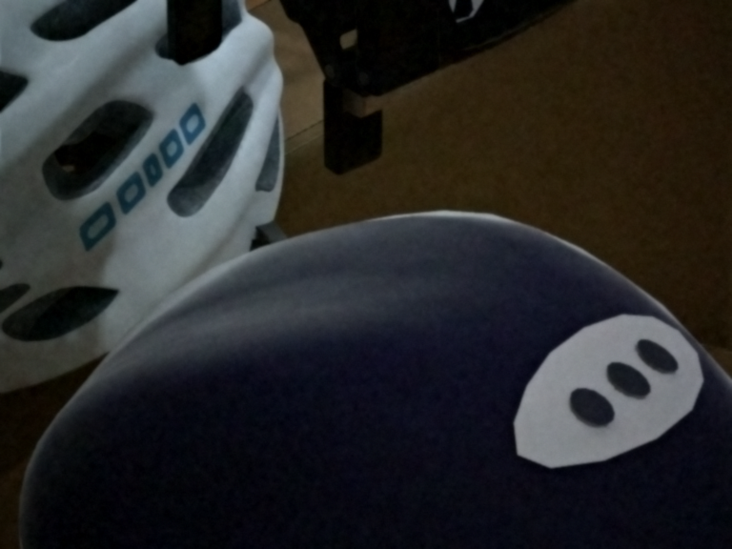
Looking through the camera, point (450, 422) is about 0.559 m away.
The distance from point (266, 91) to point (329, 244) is 0.572 m.
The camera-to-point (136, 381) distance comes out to 0.572 m.
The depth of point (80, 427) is 0.571 m.
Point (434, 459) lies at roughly 0.554 m from the camera.
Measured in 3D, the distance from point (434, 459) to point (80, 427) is 0.070 m.
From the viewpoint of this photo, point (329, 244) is 0.635 m away.
